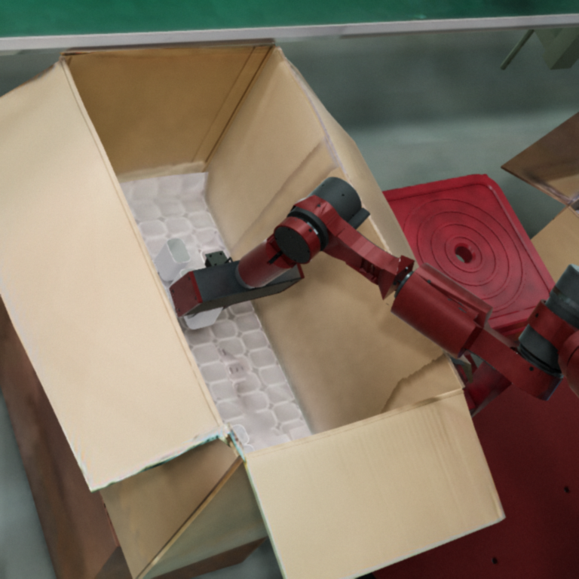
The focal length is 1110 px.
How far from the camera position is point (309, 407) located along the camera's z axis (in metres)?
1.61

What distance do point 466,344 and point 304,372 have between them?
0.41 meters

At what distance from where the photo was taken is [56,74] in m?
1.35

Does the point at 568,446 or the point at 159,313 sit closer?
the point at 159,313

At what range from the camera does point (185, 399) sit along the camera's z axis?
3.899 ft

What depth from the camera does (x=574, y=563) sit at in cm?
169.3

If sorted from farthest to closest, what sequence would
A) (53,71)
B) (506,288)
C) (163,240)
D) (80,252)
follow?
(506,288) → (163,240) → (53,71) → (80,252)

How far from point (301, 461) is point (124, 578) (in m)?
0.56

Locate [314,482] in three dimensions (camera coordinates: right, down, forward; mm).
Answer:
(27, 208, 1197)

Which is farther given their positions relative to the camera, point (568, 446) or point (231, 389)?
point (568, 446)

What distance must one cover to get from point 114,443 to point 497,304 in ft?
2.65

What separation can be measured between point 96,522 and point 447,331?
0.58 m

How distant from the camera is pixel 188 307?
142.1 cm

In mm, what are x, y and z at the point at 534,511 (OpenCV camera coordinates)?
(378, 343, 1715)

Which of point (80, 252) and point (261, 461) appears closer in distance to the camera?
point (261, 461)

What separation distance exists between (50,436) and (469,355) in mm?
844

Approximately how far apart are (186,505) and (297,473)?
0.16 metres

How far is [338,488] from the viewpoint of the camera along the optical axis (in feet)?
3.96

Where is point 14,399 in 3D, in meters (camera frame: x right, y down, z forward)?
(-0.447, 0.178, 1.803)

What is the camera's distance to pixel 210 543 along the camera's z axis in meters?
1.43

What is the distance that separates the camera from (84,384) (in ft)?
3.94

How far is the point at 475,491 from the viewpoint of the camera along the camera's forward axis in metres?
1.29

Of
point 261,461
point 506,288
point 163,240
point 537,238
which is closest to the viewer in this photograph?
point 261,461
